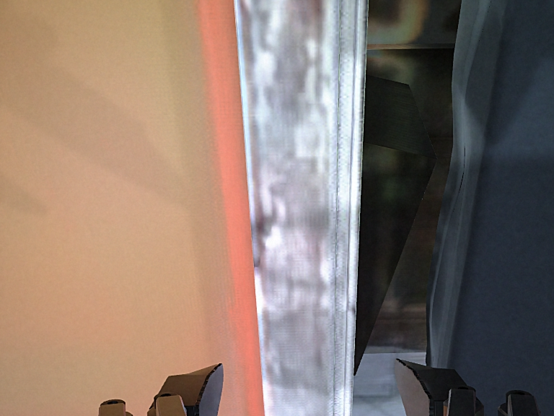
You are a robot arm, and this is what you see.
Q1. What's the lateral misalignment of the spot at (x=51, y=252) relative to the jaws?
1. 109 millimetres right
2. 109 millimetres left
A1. 2

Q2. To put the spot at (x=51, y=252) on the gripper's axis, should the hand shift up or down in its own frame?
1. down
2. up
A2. 2

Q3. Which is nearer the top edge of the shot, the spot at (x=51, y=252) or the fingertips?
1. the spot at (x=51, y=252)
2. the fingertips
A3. 1

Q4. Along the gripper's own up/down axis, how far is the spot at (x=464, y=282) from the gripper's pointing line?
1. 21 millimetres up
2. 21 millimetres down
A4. 1

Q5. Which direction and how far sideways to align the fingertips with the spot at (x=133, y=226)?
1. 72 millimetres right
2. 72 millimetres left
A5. 2

